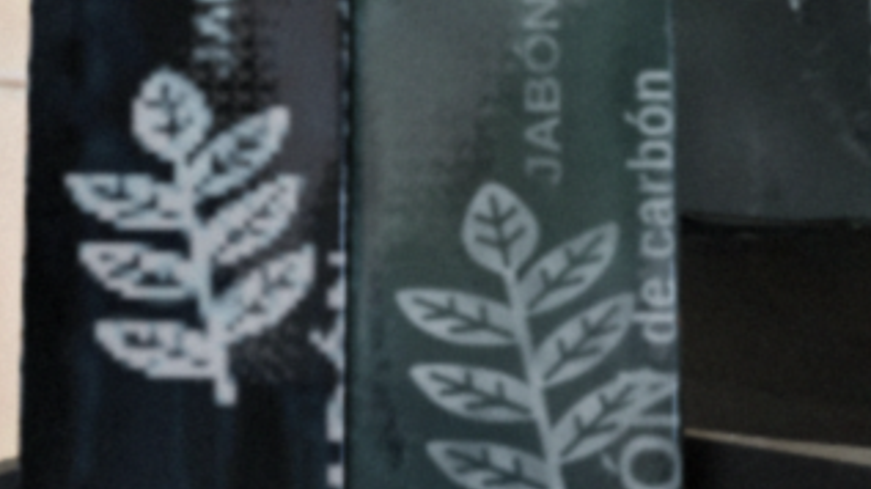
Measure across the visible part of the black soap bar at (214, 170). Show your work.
Real size ≈ 3.4 cm
Edges: (24, 168), (345, 172)
Apparent size = √((345 − 24)² + (172 − 168)²) = 321 px
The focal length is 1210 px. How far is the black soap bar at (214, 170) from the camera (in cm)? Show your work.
Depth = focal length × real size / apparent size = 1210 × 3.4 / 321 = 12.8 cm
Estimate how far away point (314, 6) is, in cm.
13.0
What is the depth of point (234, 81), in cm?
12.9
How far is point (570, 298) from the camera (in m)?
0.125
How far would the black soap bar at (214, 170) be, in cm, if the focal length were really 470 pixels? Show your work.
Depth = focal length × real size / apparent size = 470 × 3.4 / 321 = 5.0 cm
